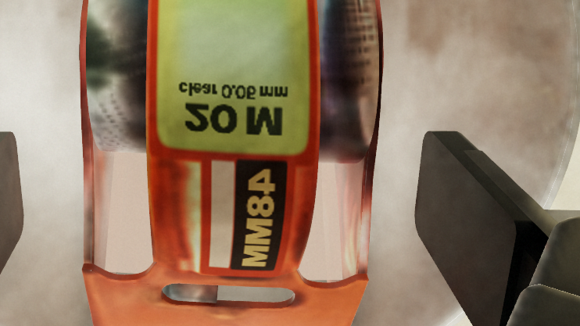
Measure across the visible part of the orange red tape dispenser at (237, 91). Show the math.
Physical size ~ 5.2 cm
Opposite edges: (79, 87), (381, 95)
Size in pixels = sqrt((381 - 79)**2 + (95 - 87)**2) = 302 px
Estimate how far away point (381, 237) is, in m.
0.160
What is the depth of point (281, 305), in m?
0.131
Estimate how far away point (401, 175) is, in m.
0.160
